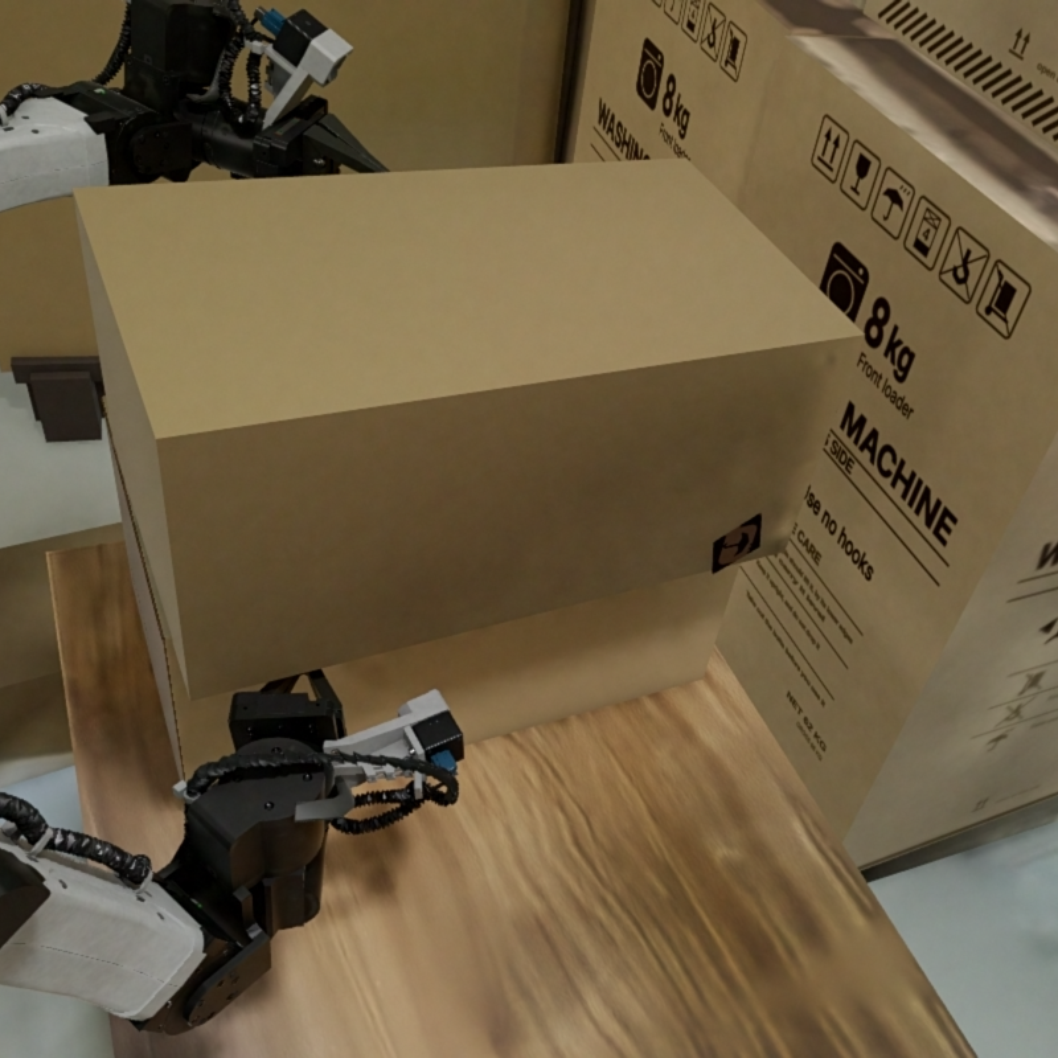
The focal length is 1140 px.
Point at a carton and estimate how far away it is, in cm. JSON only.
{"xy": [368, 446], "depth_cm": 68.1}
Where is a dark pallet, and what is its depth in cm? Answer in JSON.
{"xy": [72, 418], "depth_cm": 224.4}
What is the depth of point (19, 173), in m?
0.787
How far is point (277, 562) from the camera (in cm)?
70.9
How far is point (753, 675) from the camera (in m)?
1.757
